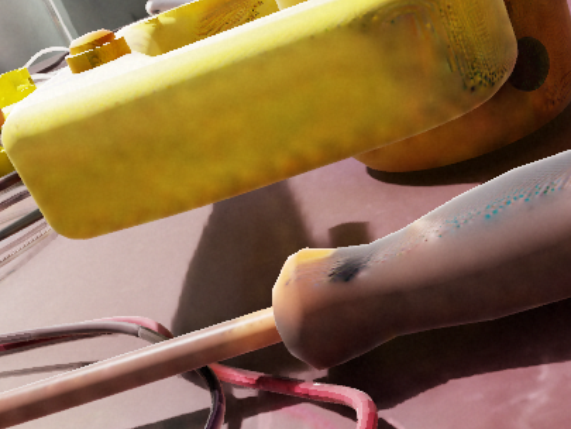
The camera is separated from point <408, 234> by 0.16 m.
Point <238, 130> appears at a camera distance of 0.18 m.
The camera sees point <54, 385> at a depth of 0.18 m.
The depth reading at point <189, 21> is 0.30 m.
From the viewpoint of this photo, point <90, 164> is 0.19 m away.
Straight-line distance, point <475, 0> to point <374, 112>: 0.03 m.
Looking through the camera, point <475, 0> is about 0.17 m away.
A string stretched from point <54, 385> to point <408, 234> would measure 0.08 m.
